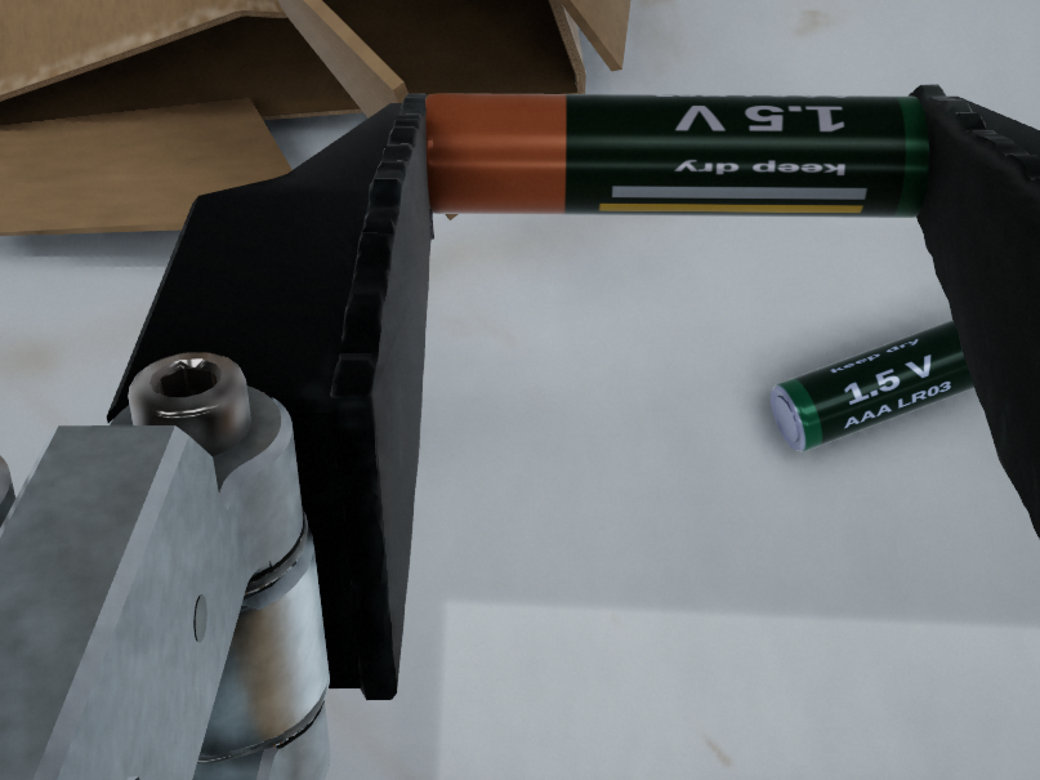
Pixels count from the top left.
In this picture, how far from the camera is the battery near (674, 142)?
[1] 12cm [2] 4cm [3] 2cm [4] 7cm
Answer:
[1]
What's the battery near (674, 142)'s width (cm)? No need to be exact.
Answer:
1cm
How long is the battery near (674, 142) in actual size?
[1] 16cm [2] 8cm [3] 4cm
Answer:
[3]
